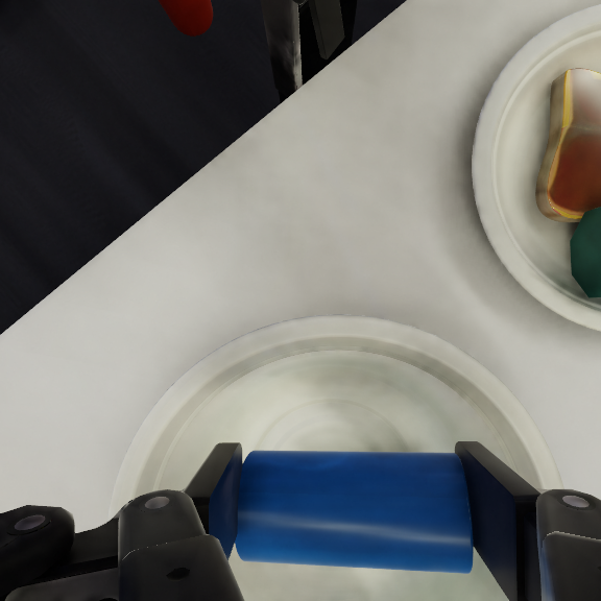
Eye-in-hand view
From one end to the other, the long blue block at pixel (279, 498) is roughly 6 centimetres.
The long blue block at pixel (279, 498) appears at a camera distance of 11 centimetres.
